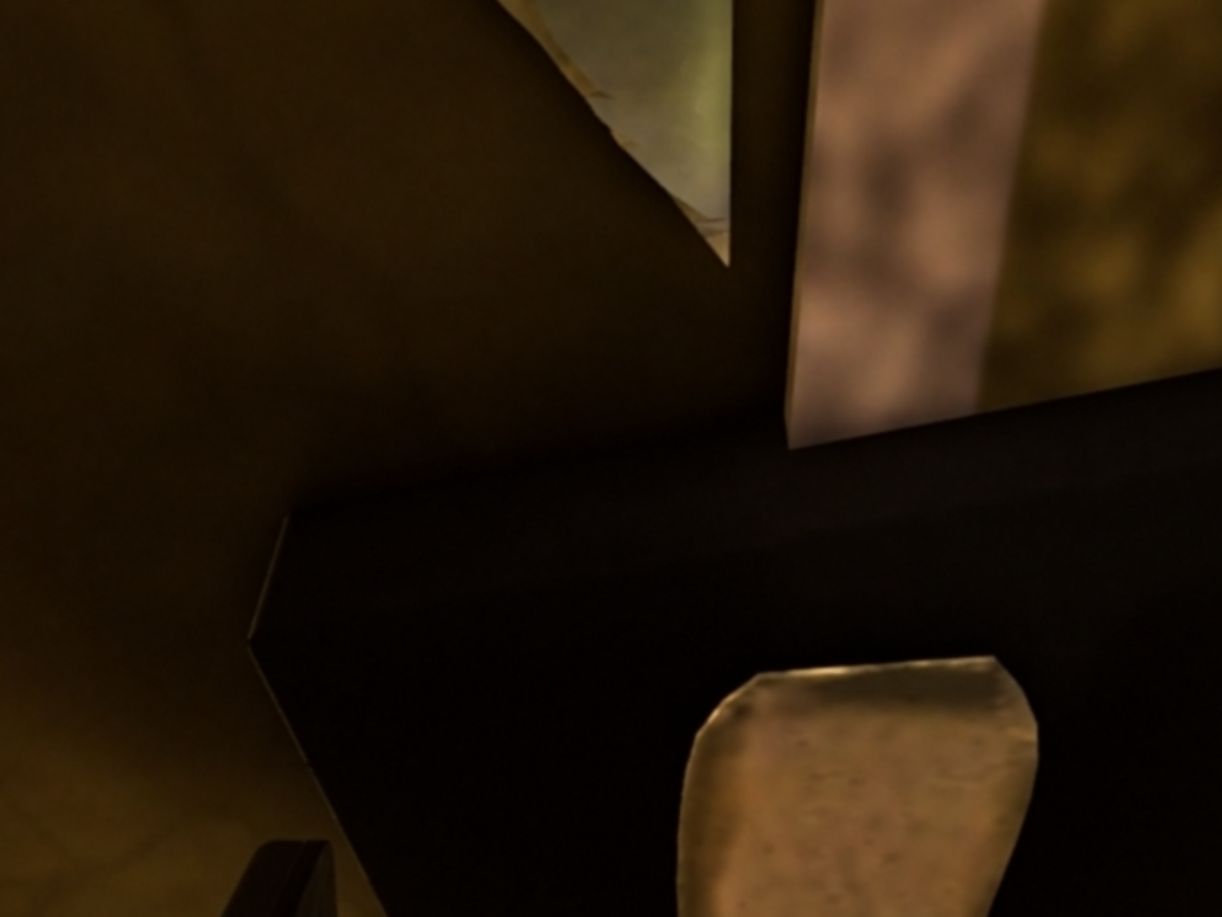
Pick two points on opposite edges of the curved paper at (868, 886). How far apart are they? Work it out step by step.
Actual size ≈ 5.0 cm
Edges: (677, 879), (996, 892)
Size in the image = √((996 − 677)² + (892 − 879)²) = 319 px
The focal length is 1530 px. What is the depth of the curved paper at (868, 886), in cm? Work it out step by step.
Depth = focal length × actual size ÷ size in the image = 1530 × 5.0 ÷ 319 = 24.0 cm
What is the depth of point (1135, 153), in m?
0.19
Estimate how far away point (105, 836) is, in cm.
27.3
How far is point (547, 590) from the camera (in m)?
0.20
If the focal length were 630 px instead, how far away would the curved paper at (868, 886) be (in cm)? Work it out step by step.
Depth = focal length × actual size ÷ size in the image = 630 × 5.0 ÷ 319 = 9.9 cm
